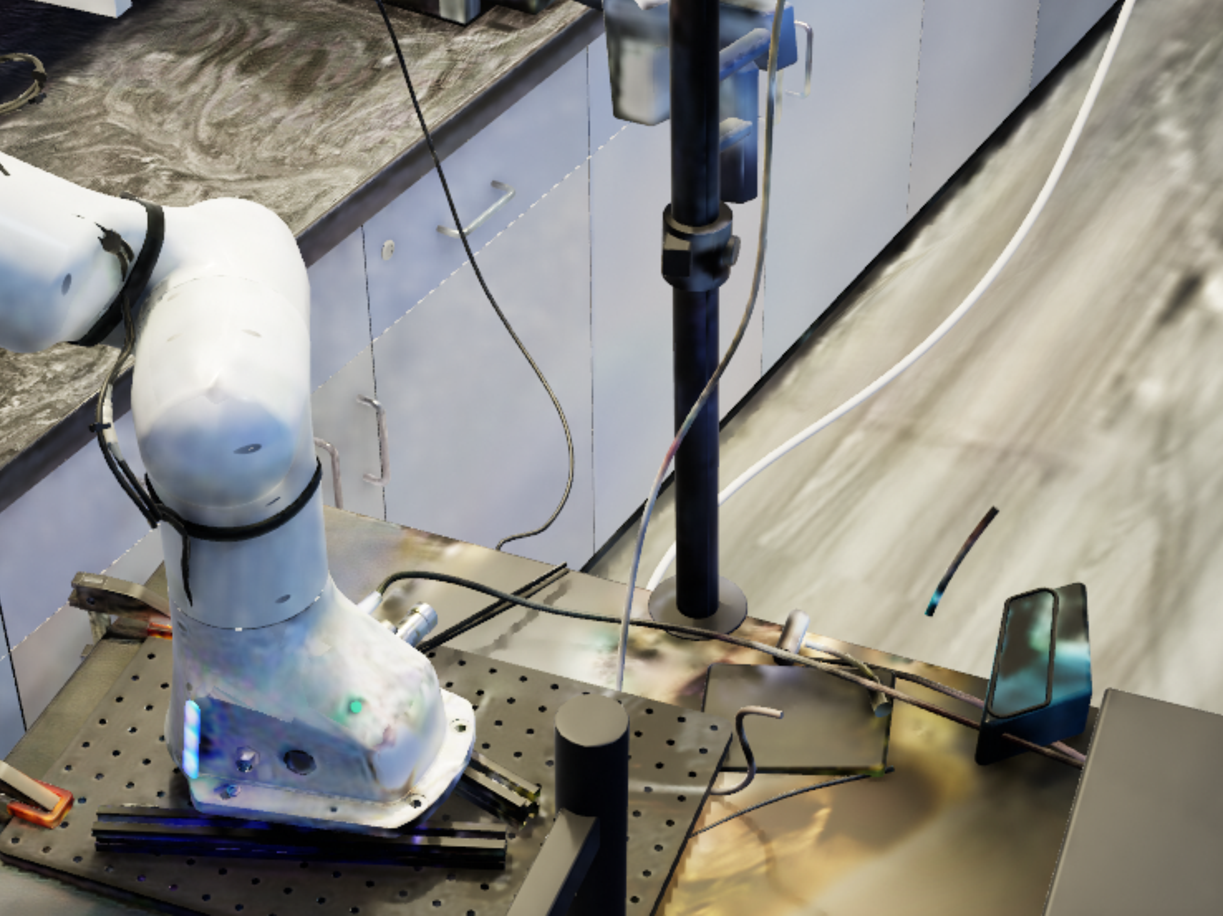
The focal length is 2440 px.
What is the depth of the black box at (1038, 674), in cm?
176.4
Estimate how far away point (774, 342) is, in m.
3.394
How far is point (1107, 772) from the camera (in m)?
1.667
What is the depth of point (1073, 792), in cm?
178.2
